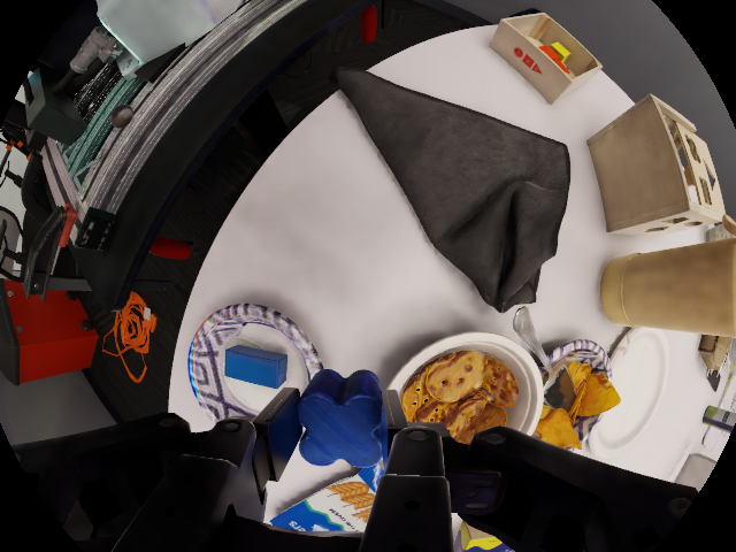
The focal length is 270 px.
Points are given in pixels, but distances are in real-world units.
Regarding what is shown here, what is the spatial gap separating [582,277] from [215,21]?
1.584ft

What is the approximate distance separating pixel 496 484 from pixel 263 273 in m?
0.270

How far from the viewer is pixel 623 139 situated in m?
0.199

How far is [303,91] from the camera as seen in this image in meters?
1.059

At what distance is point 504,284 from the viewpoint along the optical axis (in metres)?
0.215

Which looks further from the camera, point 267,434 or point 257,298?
point 257,298

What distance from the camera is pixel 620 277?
0.221m

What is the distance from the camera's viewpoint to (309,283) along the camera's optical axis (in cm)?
27.0

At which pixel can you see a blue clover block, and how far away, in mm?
[339, 421], 97 mm

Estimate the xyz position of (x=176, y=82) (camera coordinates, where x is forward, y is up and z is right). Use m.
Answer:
(0.154, 0.170, -0.168)

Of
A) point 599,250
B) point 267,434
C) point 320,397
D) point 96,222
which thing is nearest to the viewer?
point 267,434

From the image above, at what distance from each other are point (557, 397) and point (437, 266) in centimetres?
20.7

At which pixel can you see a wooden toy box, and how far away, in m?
(633, 169), 0.197 m

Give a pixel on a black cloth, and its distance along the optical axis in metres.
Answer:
(505, 208), 0.231 metres

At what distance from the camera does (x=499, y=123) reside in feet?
0.867

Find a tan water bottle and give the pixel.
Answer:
(642,280)

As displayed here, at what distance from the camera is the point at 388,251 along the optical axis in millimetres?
270

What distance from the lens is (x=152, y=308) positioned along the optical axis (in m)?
1.022

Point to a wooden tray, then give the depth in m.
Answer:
(519, 45), 0.237 m

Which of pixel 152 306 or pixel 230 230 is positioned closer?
pixel 230 230

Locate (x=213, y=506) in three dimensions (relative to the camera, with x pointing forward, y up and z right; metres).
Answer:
(0.025, -0.034, -0.023)

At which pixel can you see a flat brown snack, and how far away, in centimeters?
(407, 406), 24.0 centimeters
